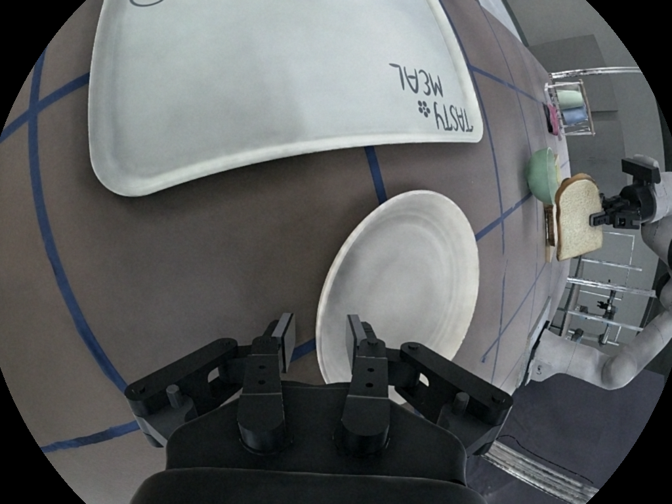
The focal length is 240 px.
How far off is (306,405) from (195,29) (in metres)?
0.220

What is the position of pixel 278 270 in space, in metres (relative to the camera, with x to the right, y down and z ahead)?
(-0.038, 0.012, 0.158)

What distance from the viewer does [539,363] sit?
1.840 feet

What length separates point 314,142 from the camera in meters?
0.146

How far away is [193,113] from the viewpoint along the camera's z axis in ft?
0.371

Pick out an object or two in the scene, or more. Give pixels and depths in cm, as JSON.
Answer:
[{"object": "light green bowl", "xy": [546, 184], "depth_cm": 32.1}, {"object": "white dish rack", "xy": [546, 85], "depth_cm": 55.9}, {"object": "light green cup", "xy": [567, 102], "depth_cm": 47.6}, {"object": "bread slice", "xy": [583, 197], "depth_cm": 24.2}]

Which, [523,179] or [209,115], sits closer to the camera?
[209,115]

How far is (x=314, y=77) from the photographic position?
0.146 m

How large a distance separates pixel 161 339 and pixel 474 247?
283mm

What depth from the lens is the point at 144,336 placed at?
0.116 m

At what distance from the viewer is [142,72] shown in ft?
0.289

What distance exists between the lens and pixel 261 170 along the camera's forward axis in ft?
0.472

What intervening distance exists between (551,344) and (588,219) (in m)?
0.542

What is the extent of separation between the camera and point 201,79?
0.110 meters

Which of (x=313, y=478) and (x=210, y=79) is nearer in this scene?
(x=313, y=478)

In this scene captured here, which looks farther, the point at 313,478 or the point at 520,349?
the point at 520,349

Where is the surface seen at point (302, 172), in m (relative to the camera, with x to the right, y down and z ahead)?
(-0.022, -0.053, 0.158)

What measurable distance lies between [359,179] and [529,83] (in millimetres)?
747
